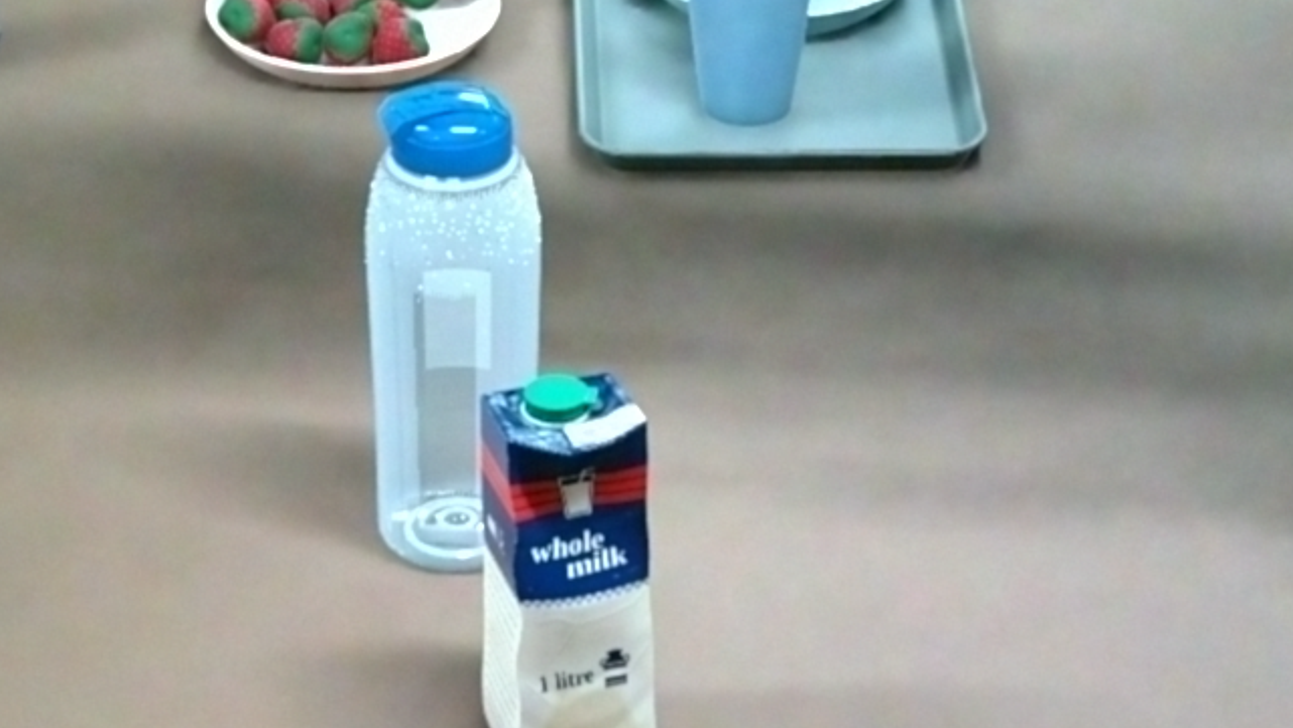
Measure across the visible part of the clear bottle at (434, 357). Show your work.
Physical size: about 8.5 cm
Opposite edges: (371, 357), (538, 357)
Size in the image = 538 - 371 = 167 px
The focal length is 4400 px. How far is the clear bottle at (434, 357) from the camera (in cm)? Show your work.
Distance from the camera = focal length * physical size / size in the image = 4400 * 8.5 / 167 = 224.0 cm
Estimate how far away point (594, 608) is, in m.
2.08
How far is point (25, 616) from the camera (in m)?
2.25
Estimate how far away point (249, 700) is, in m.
2.19
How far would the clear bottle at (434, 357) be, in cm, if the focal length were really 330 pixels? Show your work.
Distance from the camera = focal length * physical size / size in the image = 330 * 8.5 / 167 = 16.8 cm
